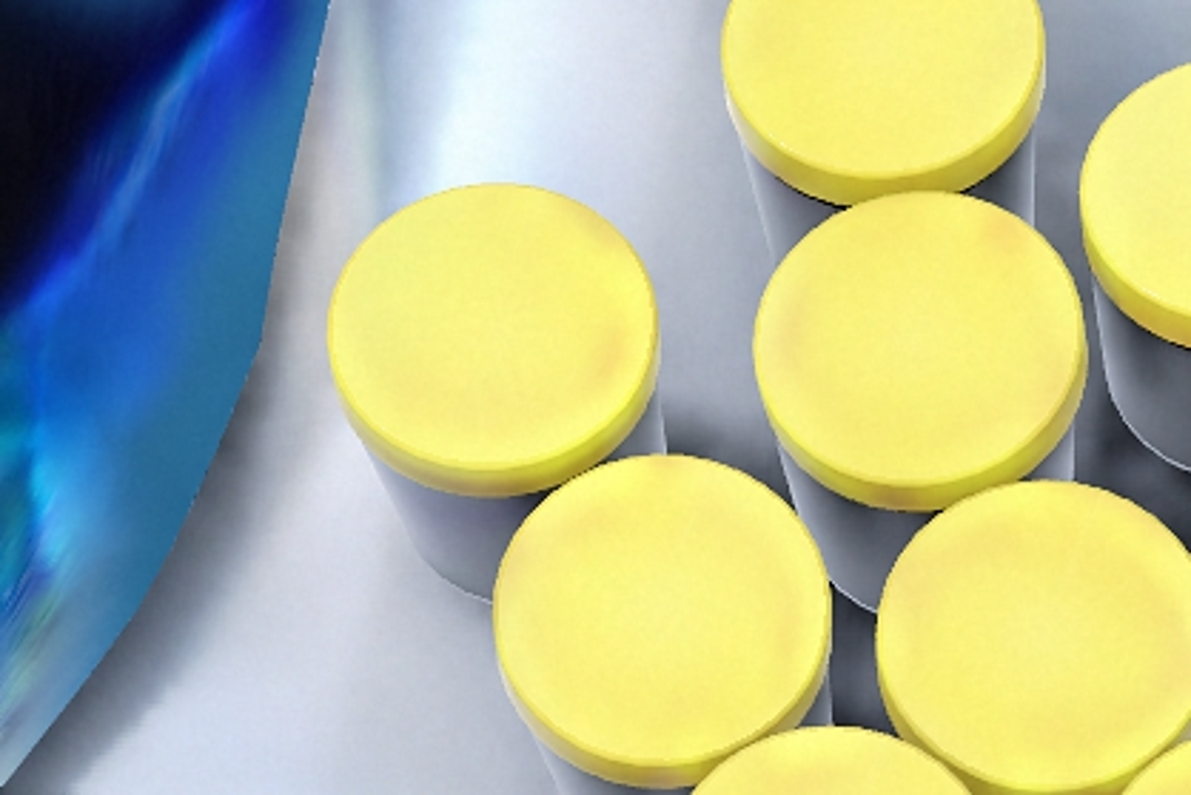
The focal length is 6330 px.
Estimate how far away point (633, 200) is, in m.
0.676
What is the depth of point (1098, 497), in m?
0.603
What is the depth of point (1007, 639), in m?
0.596
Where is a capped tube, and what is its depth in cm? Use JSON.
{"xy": [907, 4], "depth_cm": 62.7}
